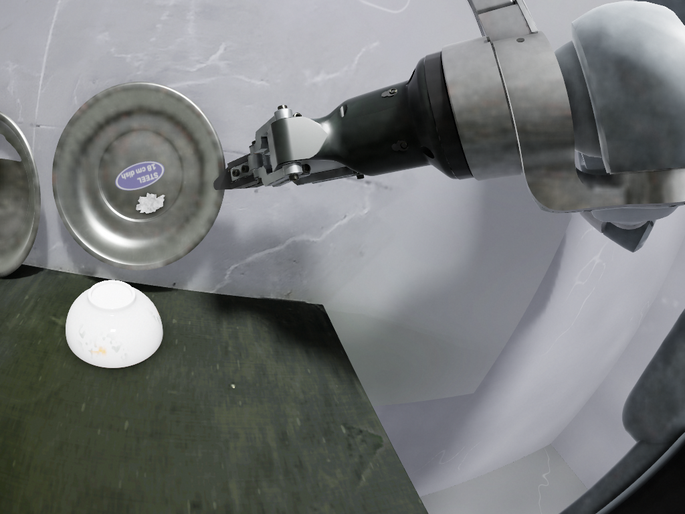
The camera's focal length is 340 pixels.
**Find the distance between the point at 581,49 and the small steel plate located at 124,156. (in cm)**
32.8 cm.

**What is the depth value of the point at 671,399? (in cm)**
12.3 cm.

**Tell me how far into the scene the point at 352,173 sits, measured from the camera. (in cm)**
22.7 cm.

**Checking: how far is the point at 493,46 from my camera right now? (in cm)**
12.8 cm.

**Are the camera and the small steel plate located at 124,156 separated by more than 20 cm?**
Yes.

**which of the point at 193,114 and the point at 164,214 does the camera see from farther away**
The point at 164,214.

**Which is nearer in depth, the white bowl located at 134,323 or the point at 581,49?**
The point at 581,49.

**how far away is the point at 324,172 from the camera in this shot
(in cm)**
22.9 cm.

